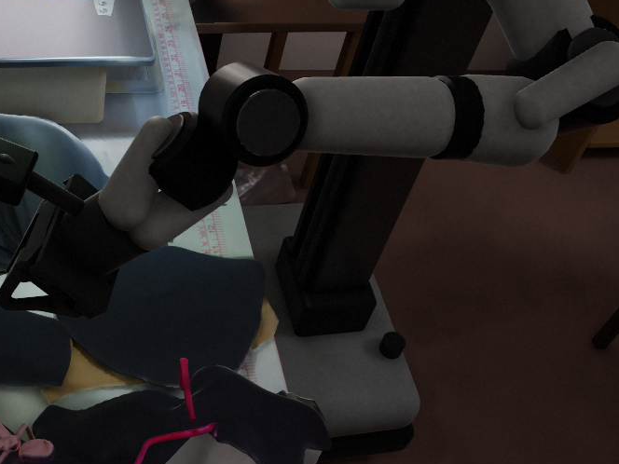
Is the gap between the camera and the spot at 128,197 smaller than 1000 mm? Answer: Yes
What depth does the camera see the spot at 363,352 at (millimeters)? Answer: 1564
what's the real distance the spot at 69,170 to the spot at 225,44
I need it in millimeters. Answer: 1387
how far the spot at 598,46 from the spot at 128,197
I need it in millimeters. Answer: 376
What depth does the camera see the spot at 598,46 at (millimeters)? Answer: 719
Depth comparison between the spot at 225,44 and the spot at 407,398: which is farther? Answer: spot at 225,44
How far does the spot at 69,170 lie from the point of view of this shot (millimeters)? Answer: 853
